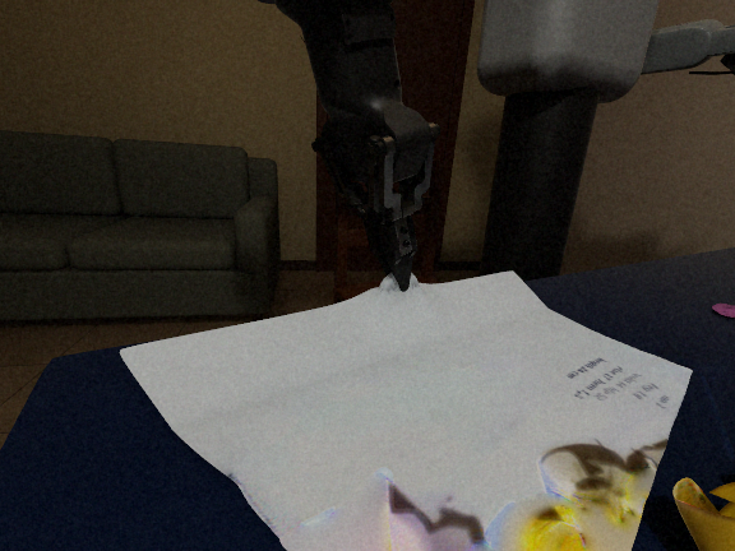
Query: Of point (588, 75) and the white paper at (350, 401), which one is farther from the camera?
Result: Point (588, 75)
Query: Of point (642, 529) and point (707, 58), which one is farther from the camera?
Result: Point (707, 58)
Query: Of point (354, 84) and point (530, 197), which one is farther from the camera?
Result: Point (530, 197)
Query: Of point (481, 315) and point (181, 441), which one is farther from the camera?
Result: Point (481, 315)
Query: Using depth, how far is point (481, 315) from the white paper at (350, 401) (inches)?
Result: 5.9 inches
